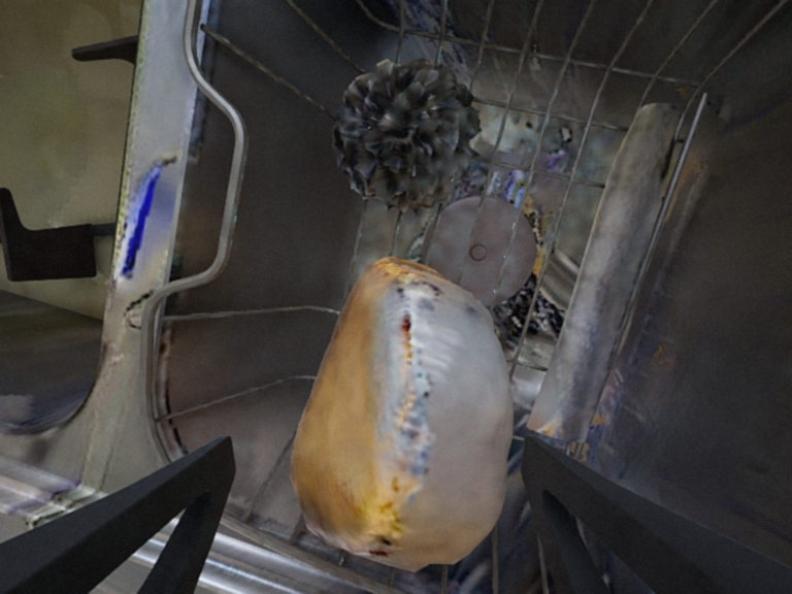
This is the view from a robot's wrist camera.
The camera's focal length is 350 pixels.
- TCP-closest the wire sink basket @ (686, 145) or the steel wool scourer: steel wool scourer
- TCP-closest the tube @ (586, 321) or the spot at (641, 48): tube
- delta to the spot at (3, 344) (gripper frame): left by 0.269 m, down by 0.030 m, forward by 0.142 m
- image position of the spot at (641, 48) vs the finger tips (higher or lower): higher
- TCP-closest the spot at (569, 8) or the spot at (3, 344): spot at (569, 8)
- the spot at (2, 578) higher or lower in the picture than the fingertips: lower
